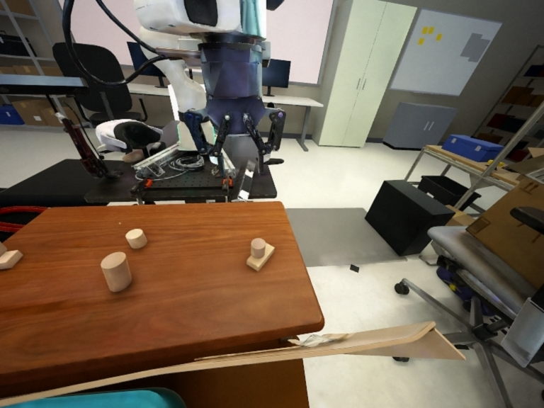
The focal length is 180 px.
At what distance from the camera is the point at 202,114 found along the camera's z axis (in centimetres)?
25.1

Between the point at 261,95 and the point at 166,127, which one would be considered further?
the point at 166,127

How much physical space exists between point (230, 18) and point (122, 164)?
79.1 cm

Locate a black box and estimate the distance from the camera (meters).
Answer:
(408, 226), 1.310 meters

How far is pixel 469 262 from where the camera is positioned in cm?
65.4

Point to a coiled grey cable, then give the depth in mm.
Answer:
(189, 168), 687 mm

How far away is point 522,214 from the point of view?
495mm

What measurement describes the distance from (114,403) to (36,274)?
0.282 meters

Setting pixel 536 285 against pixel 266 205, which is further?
pixel 536 285

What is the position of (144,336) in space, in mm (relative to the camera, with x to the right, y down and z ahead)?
(-181, 189, 257)

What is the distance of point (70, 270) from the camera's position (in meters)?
0.324

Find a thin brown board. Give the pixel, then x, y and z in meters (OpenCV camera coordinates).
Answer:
(428, 343), at (0.140, 0.125, 0.161)

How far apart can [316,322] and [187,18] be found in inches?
15.64

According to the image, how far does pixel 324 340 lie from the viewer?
24.2 centimetres

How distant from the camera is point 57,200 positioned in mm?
895

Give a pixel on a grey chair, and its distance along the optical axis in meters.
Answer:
[518,343], 0.526 meters

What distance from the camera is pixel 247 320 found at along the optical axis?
0.285m

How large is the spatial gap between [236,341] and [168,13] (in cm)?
37.7

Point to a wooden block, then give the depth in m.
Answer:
(259, 263), 0.352 m

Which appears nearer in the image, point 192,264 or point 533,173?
point 192,264

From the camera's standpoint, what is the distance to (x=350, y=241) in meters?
1.473

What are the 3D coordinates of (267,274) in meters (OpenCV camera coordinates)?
(-0.009, 0.137, 0.352)
